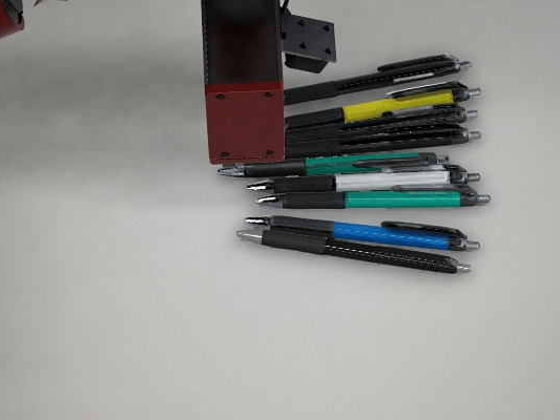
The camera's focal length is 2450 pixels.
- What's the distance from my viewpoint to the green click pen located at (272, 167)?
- ~152 centimetres
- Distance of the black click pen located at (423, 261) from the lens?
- ~148 centimetres
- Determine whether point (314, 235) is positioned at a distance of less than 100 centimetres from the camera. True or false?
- false
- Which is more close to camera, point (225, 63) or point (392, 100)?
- point (225, 63)
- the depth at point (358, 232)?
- ~149 centimetres
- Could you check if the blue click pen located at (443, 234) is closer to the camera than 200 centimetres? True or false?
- true
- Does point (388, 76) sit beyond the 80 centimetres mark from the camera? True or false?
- true
